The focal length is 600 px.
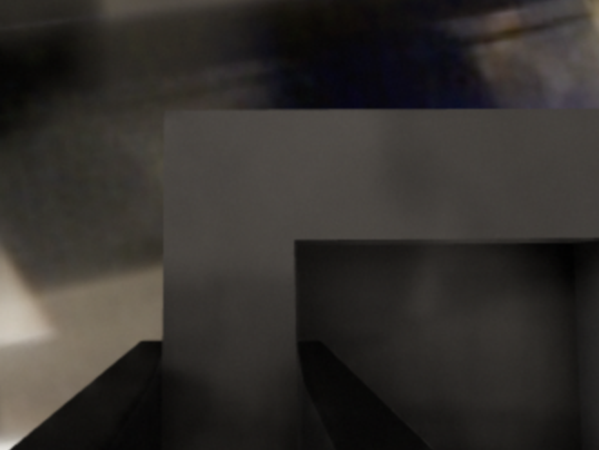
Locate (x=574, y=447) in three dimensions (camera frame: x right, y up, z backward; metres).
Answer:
(0.047, -0.038, -0.107)

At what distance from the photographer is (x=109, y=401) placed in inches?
2.93

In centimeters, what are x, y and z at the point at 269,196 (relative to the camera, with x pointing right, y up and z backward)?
(-0.5, 0.4, -9.1)

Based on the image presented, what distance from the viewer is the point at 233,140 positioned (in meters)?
0.091

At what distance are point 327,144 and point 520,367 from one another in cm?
5.2

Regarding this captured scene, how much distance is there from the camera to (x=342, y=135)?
9.2cm

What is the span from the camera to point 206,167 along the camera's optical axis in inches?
3.57

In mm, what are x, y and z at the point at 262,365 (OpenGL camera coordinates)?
(-6, -21, -89)

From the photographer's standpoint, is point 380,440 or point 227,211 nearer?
point 380,440

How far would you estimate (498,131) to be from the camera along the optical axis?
0.094 m

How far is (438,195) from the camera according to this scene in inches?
3.64

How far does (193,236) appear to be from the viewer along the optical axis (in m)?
0.090

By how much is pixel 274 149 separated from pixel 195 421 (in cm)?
4.2

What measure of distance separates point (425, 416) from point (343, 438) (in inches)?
1.65

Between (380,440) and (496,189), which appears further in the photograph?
(496,189)

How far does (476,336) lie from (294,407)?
3.7 centimetres

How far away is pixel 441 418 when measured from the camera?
0.347ft

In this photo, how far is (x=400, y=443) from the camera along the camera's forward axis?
0.068 m

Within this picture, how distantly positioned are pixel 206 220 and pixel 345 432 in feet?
0.123

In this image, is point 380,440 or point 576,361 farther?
point 576,361
